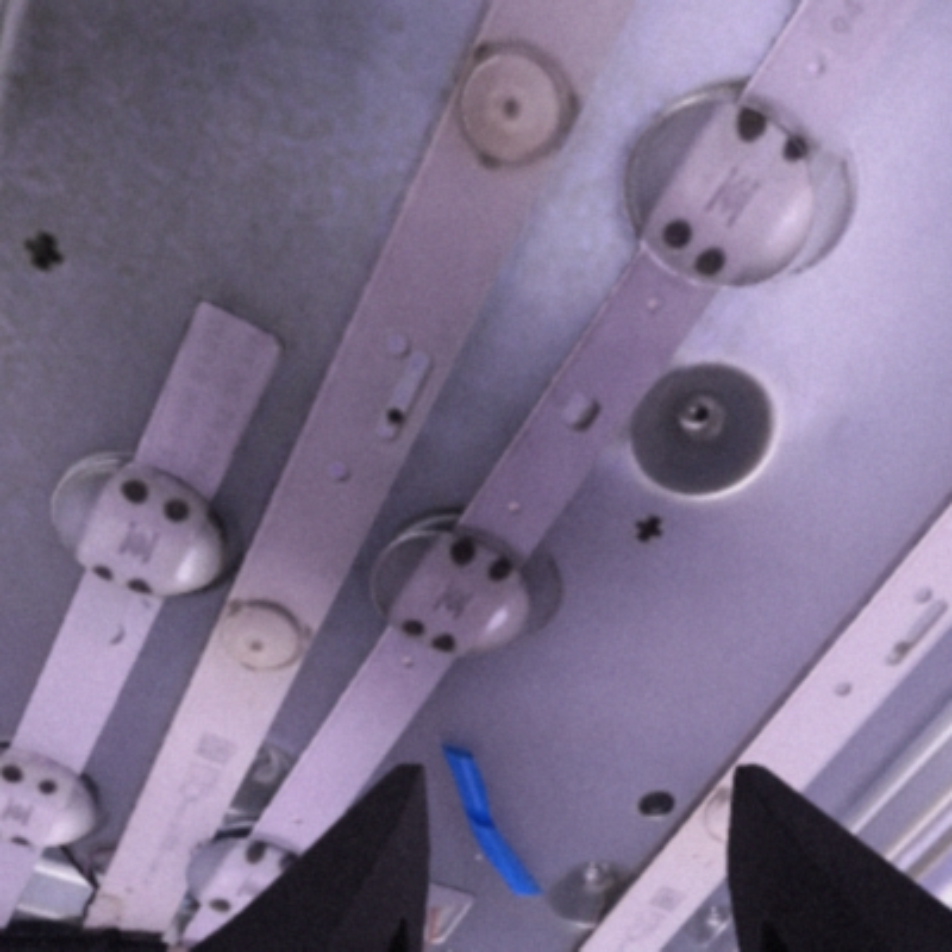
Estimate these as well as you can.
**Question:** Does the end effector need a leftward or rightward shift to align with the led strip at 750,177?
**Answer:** I'm going with right.

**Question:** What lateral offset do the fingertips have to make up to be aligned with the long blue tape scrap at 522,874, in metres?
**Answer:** Probably 0.009 meters left.

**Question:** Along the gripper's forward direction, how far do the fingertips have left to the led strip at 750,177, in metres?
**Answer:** 0.055 meters in the pointing direction.

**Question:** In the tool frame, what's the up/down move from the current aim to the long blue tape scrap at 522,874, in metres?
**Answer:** Nudge it 0.085 meters down.

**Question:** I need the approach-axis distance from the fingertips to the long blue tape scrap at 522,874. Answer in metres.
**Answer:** 0.076 meters from the fingertips.

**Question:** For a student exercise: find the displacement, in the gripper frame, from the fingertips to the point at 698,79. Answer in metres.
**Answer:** Travel 0.018 meters right, 0.077 meters up and 0.061 meters forward.

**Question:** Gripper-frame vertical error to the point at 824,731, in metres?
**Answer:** The gripper's vertical error to the point at 824,731, expressed in its own frame, is 0.045 meters down.

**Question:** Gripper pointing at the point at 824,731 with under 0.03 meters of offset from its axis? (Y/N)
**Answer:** N

